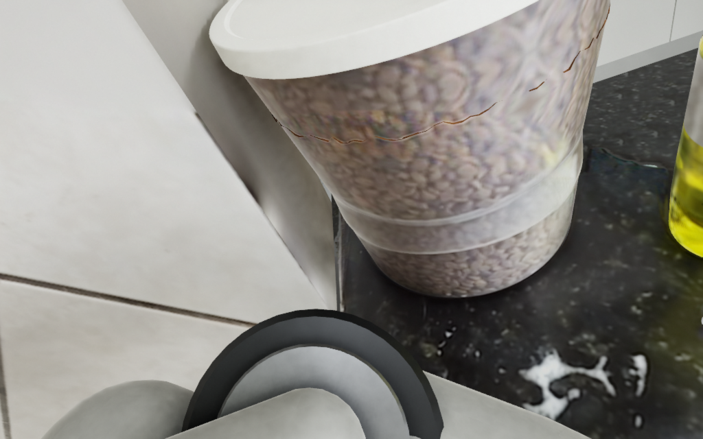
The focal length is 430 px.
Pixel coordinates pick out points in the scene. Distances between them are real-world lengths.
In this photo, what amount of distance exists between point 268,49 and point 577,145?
0.584 ft

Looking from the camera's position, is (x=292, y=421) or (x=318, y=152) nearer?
(x=292, y=421)

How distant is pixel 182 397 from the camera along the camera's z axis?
0.164 metres

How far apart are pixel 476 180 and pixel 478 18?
0.082m

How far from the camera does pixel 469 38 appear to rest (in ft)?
0.492

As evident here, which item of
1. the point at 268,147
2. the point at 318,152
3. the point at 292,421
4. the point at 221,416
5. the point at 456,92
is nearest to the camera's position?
the point at 292,421

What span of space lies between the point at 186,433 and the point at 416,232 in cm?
15.4

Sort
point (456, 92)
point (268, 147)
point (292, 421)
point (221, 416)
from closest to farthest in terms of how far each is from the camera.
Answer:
point (292, 421)
point (221, 416)
point (456, 92)
point (268, 147)

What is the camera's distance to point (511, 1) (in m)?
0.140

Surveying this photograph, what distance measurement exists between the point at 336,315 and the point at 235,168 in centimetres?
10.7

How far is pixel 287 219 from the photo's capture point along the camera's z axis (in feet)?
0.900

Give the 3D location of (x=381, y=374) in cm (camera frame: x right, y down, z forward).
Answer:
(1.0, 5.2, 14.4)

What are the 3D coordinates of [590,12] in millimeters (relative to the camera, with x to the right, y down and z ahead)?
(95, -82, 169)

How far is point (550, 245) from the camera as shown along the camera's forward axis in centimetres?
27.2

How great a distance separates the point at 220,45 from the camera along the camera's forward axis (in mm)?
191

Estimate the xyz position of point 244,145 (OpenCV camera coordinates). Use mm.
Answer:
(-61, -42, 242)

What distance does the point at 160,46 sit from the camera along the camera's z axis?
0.598 feet

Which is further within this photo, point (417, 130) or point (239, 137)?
point (239, 137)

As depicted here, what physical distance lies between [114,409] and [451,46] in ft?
0.571

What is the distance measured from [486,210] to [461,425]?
0.381ft

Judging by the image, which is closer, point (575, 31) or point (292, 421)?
point (292, 421)

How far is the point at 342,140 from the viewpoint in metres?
0.197

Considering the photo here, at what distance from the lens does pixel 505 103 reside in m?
0.175
